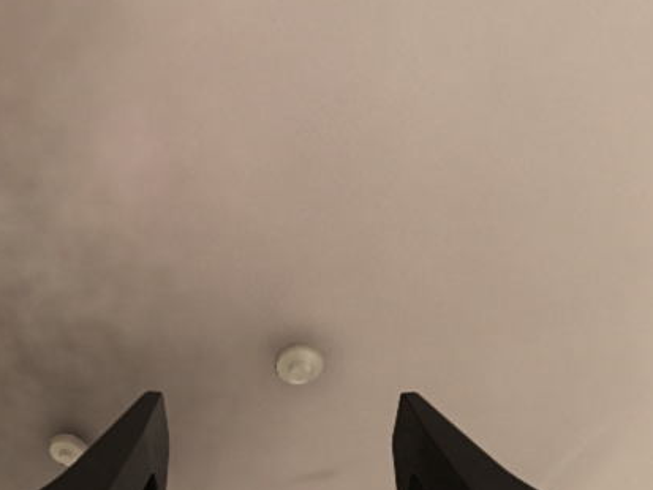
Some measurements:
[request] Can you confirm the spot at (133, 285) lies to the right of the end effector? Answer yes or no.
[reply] no
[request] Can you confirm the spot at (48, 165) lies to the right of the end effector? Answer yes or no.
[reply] no
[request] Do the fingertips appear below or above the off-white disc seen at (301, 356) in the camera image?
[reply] below
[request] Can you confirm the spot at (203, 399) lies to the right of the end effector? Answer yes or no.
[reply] no
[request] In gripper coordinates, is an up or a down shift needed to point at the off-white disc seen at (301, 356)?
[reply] down
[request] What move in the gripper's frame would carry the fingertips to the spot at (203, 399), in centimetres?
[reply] left 2.3, down 4.3 and forward 5.1
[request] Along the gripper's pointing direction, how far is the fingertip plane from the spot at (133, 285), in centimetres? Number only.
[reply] 5.1
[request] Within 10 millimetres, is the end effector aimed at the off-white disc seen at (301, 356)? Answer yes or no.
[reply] no
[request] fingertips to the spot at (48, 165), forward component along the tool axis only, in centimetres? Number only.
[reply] 5.1
